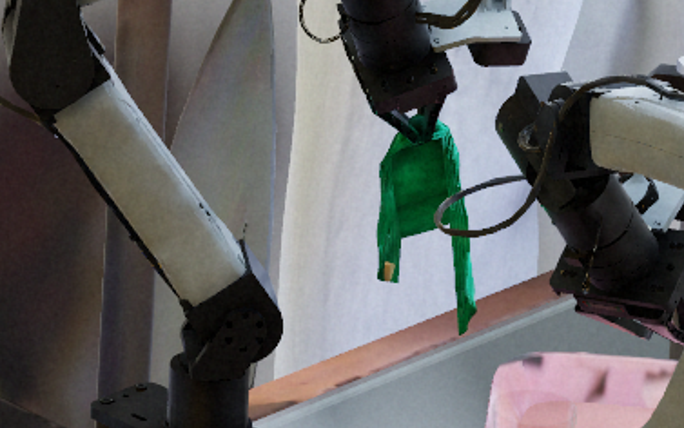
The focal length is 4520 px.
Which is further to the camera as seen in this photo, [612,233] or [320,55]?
[320,55]

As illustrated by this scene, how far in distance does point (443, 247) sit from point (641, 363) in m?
0.227

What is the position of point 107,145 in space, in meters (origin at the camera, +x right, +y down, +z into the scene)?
(-0.175, -0.051, 3.382)

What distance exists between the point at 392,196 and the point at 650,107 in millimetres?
421

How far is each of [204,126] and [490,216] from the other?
1.248 ft

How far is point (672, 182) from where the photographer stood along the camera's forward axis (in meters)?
3.090

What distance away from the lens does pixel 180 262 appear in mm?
3425

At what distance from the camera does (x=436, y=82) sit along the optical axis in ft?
11.177

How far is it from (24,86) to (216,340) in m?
0.258

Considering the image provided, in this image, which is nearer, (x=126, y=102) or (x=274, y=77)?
(x=126, y=102)

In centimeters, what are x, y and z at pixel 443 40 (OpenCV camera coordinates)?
(7.7, -13.1, 342.0)

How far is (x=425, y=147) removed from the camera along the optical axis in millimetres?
3522

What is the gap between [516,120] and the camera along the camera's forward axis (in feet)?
10.822

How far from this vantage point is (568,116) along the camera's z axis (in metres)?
3.189

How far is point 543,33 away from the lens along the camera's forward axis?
3.685 meters

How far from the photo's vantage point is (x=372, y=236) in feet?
12.218

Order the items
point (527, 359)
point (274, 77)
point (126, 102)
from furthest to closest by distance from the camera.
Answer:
point (274, 77) → point (527, 359) → point (126, 102)
